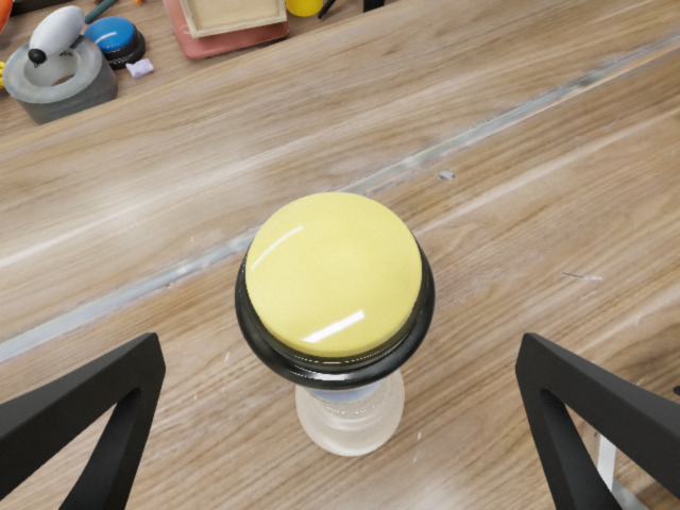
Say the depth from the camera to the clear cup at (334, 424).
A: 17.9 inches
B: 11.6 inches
B
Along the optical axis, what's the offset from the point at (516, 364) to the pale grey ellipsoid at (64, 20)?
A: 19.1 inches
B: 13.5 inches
A
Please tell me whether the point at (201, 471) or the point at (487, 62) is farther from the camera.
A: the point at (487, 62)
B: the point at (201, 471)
A
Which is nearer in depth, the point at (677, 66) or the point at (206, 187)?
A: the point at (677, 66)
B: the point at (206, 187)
B
